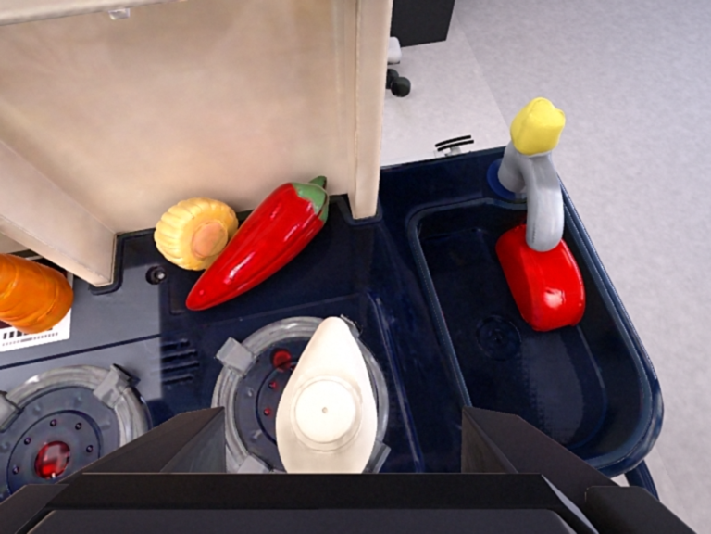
<question>Judging from the image, how far is the grey faucet at <536, 164> from the red chili pepper at <276, 241>?</question>
<answer>13 centimetres</answer>
<question>Judging from the image, how far is the yellow ridged toy at <182, 245> from the red round toy at <532, 285>?</question>
<answer>18 centimetres</answer>
<question>Judging from the image, how far is the white bottle at <325, 409> from pixel <262, 426>?</question>
<answer>11 centimetres</answer>
<question>Judging from the image, how far is the orange carrot at <50, 299> from pixel <193, 426>?</question>
<answer>17 centimetres</answer>
<question>Judging from the image, how far is pixel <315, 344> from pixel <99, 433>?</question>
<answer>13 centimetres</answer>
<question>Judging from the image, how far is pixel <658, 198> from pixel <223, 378>?</question>
<answer>99 centimetres</answer>
<question>Can you tell if the orange carrot at <50, 299> is closer to the camera than the white bottle at <325, 409>?</question>
<answer>nope</answer>
<question>How much distance separates the camera from the red round toy at <532, 285>?</question>
<answer>21 centimetres</answer>
